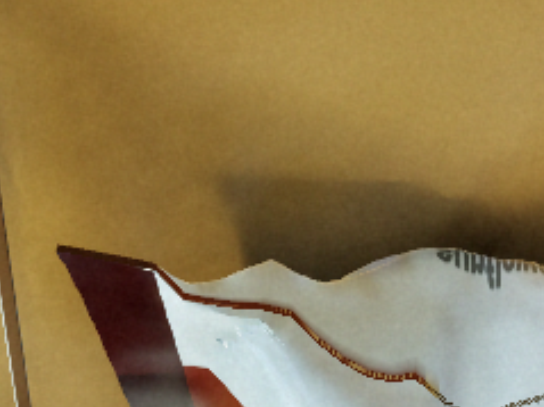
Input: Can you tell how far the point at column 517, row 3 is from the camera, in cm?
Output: Close to 13.3 cm.
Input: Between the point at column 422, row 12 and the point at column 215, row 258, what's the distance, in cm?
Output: I'd say 3.5 cm.
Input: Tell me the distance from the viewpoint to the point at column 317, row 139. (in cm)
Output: Its depth is about 14.5 cm.
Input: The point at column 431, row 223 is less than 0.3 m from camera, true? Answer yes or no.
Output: yes
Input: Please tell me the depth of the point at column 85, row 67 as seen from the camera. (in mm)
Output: 142 mm or so.
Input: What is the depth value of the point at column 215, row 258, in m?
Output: It's 0.155 m away.
